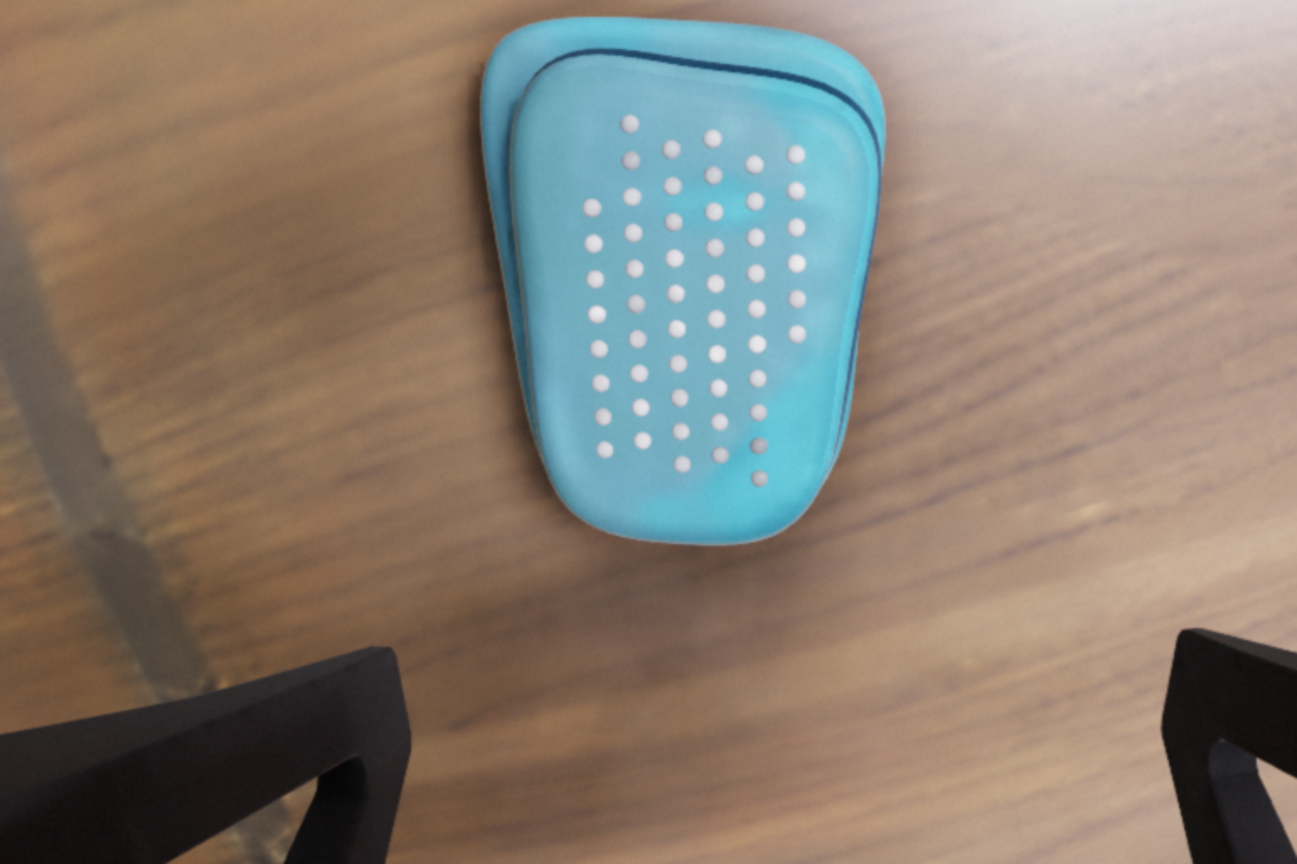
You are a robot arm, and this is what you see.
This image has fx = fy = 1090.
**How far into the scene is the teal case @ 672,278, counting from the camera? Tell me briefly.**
About 17 cm.

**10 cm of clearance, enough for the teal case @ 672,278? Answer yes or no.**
yes

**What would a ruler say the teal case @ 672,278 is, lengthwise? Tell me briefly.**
I make the teal case @ 672,278 about 9 cm.

